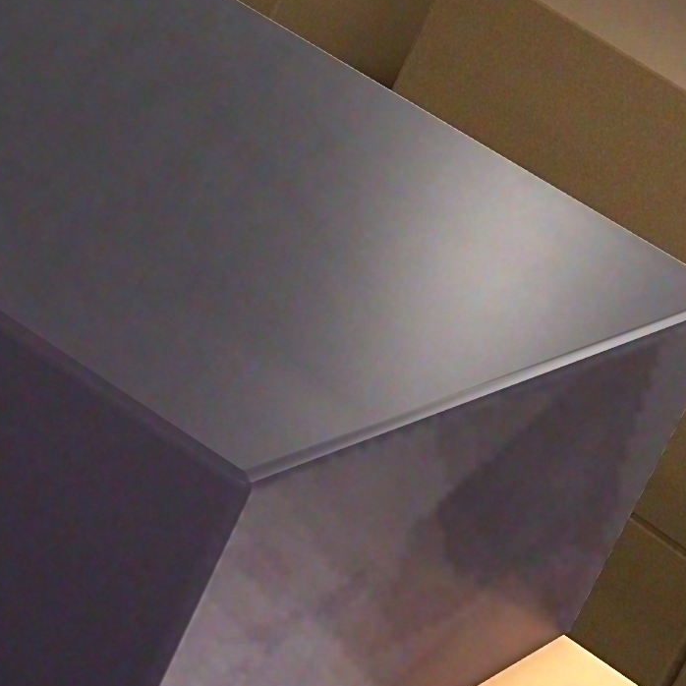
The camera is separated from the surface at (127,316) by 67.6 cm.
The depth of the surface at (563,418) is 80.6 cm.
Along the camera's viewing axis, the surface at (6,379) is 64.3 cm out.
